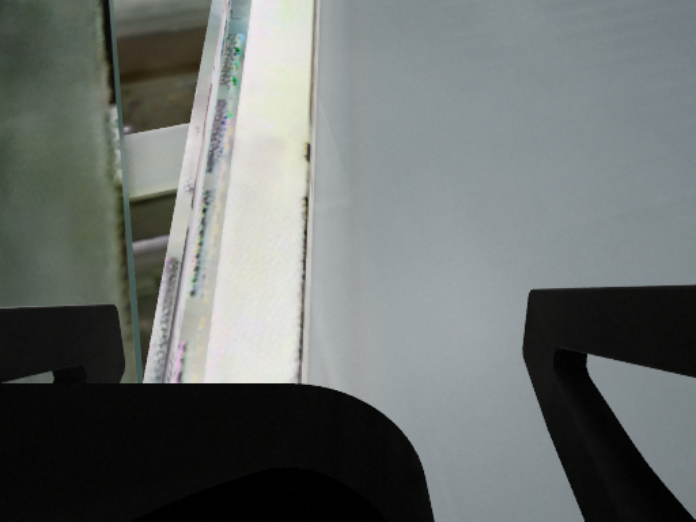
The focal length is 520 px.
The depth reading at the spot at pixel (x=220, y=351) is 12.6 cm.
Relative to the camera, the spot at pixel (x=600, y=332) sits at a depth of 7.3 cm.
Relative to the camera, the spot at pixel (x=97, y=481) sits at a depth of 1.7 cm.
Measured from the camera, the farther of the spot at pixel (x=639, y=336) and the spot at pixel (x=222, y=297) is the spot at pixel (x=222, y=297).
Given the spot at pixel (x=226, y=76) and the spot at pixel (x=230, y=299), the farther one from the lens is the spot at pixel (x=226, y=76).
